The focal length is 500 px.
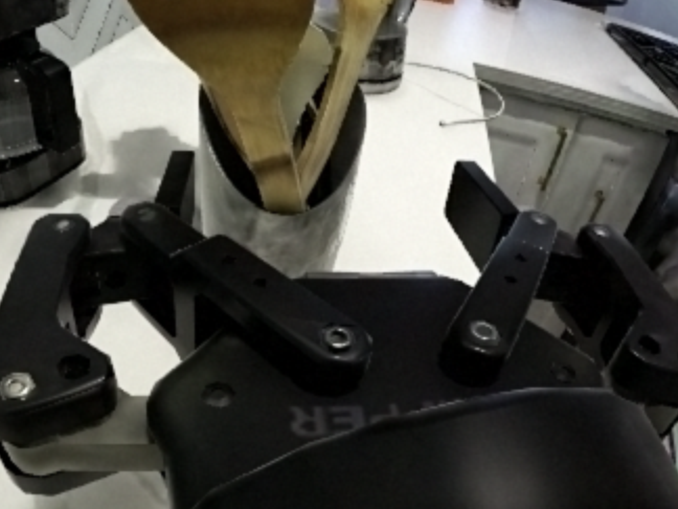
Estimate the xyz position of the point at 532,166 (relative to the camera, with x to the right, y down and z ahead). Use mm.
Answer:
(429, -173, 1044)

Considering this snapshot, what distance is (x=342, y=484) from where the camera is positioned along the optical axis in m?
0.044

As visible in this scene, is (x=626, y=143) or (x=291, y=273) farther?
(x=626, y=143)

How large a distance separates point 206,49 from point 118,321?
26.4cm

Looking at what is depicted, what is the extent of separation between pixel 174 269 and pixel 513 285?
0.067 metres

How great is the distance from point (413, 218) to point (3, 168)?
15.97 inches

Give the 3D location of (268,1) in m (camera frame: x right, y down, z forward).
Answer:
(-0.019, -0.078, 0.141)

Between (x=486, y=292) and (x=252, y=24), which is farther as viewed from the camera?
(x=252, y=24)

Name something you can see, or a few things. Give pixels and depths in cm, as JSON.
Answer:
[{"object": "glass carafe", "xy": [30, 91], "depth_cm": 36.6}, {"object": "slotted wooden spoon", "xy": [363, 5], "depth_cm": 31.1}]

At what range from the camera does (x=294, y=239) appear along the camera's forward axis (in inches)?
11.29

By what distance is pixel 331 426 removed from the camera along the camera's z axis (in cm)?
7.3

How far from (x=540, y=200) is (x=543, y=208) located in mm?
25

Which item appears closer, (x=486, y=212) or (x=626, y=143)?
(x=486, y=212)

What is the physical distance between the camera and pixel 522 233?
122 mm

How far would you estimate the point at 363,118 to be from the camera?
31.8 centimetres

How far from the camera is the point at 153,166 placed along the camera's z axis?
1.661 feet

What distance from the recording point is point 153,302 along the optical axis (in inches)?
4.62

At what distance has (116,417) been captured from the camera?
0.074m
